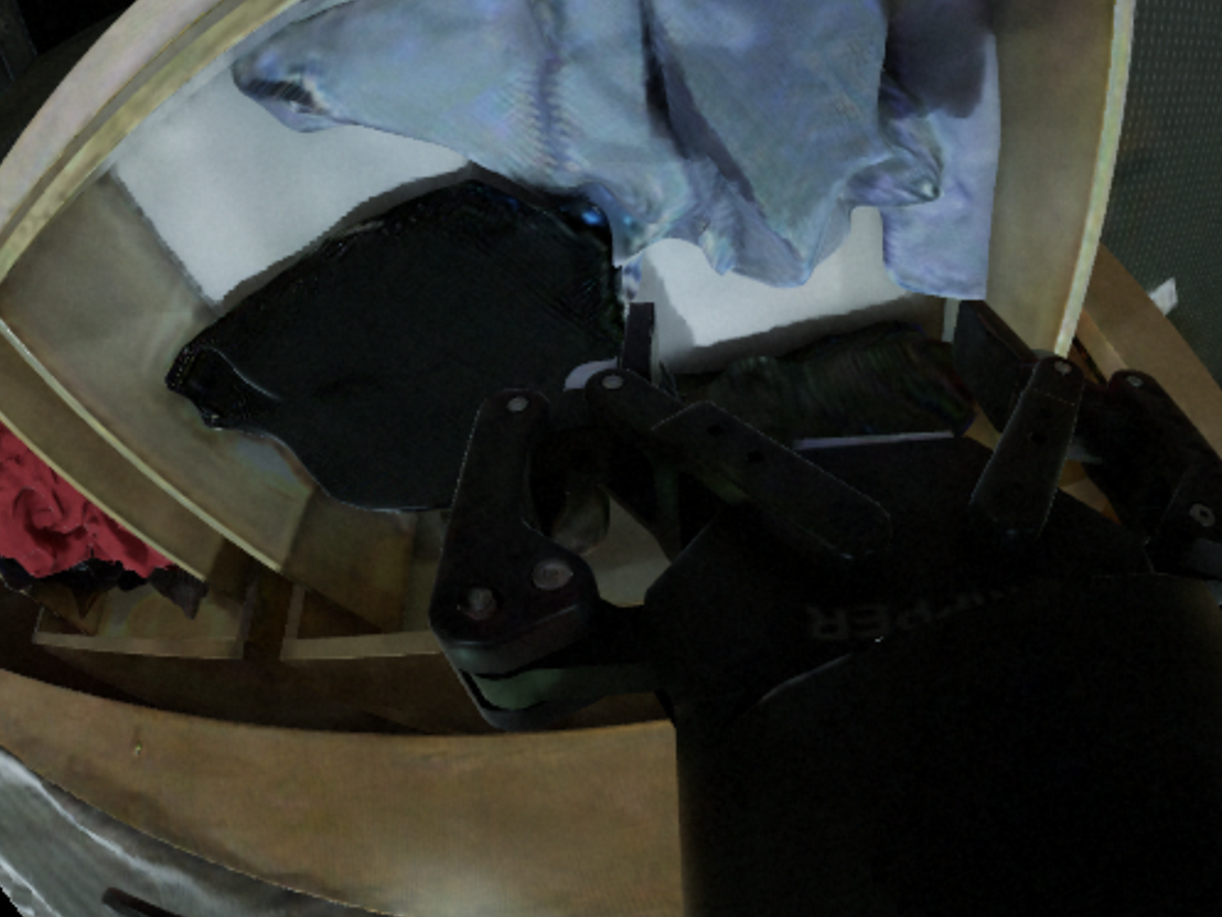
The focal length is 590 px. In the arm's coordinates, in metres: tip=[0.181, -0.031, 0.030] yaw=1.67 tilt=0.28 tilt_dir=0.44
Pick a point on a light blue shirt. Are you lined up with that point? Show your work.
Light blue shirt: pixel (788, 40)
Going straight down, the gripper lands at: (741, 158)
Error right in the picture ≈ 0.026 m
Error up in the picture ≈ 0.045 m
Picture right, in the arm's axes = (cos(yaw), sin(yaw)) = (cos(1.67), sin(1.67)) = (-0.099, 0.995)
Picture up, in the arm's axes = (-sin(yaw), cos(yaw)) = (-0.995, -0.099)
Move = error right × picture right + error up × picture up = 0.026 × (-0.099, 0.995) + 0.045 × (-0.995, -0.099) = (-0.047, 0.021) m
Goal = tip + move = (0.181, -0.031) + (-0.047, 0.021) = (0.134, -0.010) m
Length of the move = √((-0.047)² + 0.021²) = 0.051 m
Lined up (within 0.02 m)? 0.051 ≥ 0.02, so no
